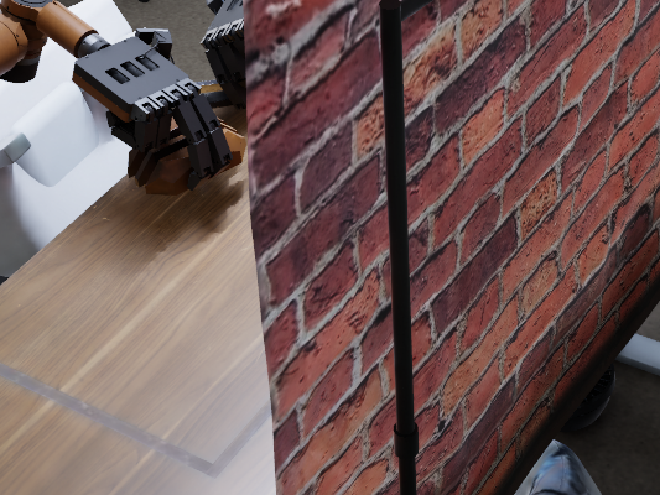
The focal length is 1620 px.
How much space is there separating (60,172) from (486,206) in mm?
1126

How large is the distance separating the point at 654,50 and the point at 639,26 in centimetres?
8.5

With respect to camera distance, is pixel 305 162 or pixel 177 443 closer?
pixel 305 162

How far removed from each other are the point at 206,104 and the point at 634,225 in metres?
0.64

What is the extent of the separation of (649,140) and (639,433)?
1.09m

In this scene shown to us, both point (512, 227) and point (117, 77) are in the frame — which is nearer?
point (512, 227)

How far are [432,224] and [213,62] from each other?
0.88 m

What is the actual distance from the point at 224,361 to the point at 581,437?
3.924 ft

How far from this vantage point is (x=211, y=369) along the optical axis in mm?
2192

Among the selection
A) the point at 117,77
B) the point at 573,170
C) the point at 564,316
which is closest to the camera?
the point at 573,170

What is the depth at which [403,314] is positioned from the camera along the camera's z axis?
5.282ft

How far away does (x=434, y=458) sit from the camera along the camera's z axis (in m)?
1.95

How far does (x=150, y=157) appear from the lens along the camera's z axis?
2.40 m

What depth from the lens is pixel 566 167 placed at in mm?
2006

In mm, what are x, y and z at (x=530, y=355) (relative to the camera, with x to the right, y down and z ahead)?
(264, 143, 2132)

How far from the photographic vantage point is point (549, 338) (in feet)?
7.13

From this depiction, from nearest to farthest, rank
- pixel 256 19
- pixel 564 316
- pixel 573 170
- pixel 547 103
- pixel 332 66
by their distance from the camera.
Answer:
1. pixel 256 19
2. pixel 332 66
3. pixel 547 103
4. pixel 573 170
5. pixel 564 316

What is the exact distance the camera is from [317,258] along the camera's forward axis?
151.8 centimetres

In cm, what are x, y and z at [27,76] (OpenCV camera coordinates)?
(-46.4, -26.3, 249.0)

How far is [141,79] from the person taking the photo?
92.03 inches

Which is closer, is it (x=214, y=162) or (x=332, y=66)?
(x=332, y=66)

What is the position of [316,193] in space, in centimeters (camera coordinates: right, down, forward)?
(-1.2, -4.9, 147.2)

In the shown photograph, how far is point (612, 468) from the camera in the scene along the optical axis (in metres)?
3.12
